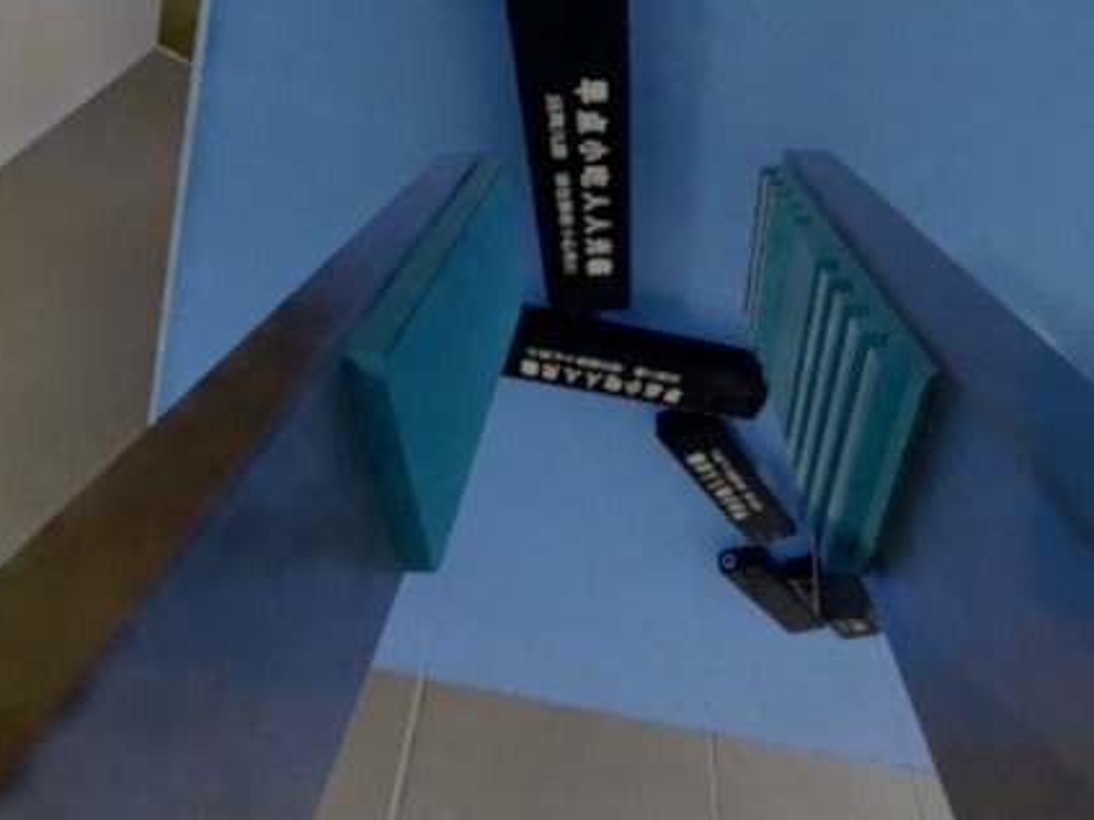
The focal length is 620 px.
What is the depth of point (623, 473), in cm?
21.8
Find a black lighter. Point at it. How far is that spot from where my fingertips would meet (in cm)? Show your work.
Where the fingertips would meet: pixel (633, 232), depth ≈ 8.3 cm
Black lighter: pixel (581, 52), depth ≈ 10.1 cm
Forward = object depth − fingertip depth = 10.1 − 8.3 = 1.8 cm
Right of the fingertips ≈ -0.7 cm
Down from the fingertips ≈ -3.3 cm
Straight-line distance = √(forward² + right² + down²) = √(1.8² + (-0.7)² + (-3.3)²) = 3.8 cm
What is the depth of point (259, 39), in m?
0.113
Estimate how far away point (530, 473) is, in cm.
22.0
